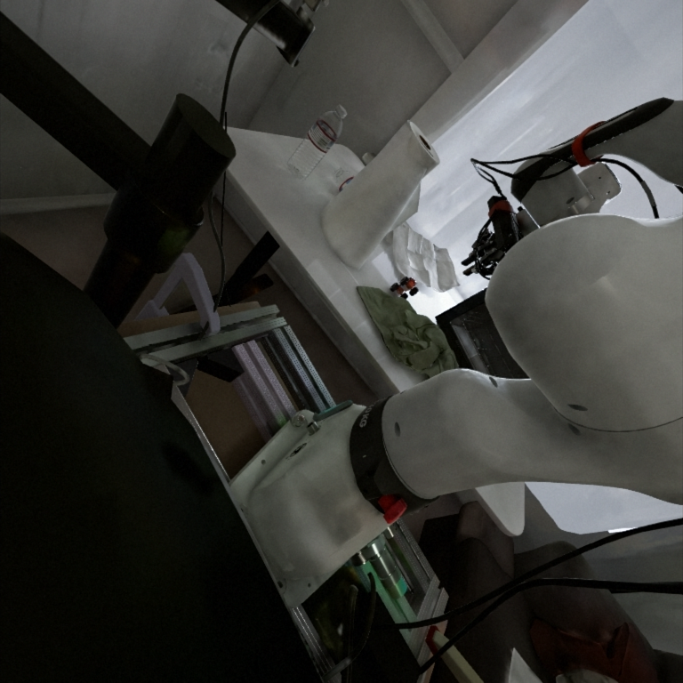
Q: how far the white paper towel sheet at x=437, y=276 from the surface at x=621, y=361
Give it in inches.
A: Around 41.1 in.
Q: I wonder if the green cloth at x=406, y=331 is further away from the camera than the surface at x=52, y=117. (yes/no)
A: Yes.
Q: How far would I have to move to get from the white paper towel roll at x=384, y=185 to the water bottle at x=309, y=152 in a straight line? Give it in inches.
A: Around 8.4 in.
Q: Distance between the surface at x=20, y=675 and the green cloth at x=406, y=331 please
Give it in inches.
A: Around 30.4 in.
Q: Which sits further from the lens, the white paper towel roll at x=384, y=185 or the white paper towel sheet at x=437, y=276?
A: The white paper towel sheet.
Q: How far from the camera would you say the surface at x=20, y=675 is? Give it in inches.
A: Around 5.9 in.
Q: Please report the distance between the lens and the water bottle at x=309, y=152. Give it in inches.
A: Around 33.1 in.
